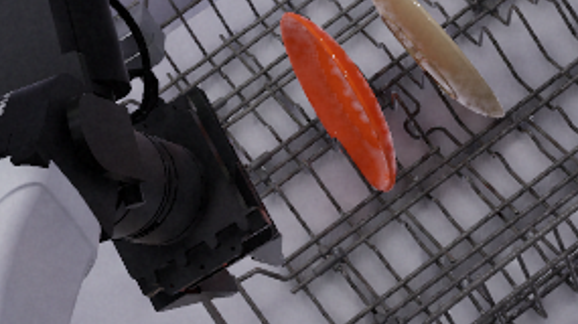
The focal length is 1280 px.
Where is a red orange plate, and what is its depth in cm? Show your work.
Location: (339, 86)
Edge pixels: (290, 12), (393, 183)
Apparent span = sqrt((393 - 290)^2 + (183 - 12)^2) = 200 px
Real span ≈ 14.4 cm
Depth = focal length * real span / apparent span = 1280 * 14.4 / 200 = 92.2 cm
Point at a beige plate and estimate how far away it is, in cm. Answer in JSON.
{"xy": [402, 7], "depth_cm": 89.4}
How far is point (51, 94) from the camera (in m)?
0.520
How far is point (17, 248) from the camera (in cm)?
46.7
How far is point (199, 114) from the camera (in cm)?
72.1
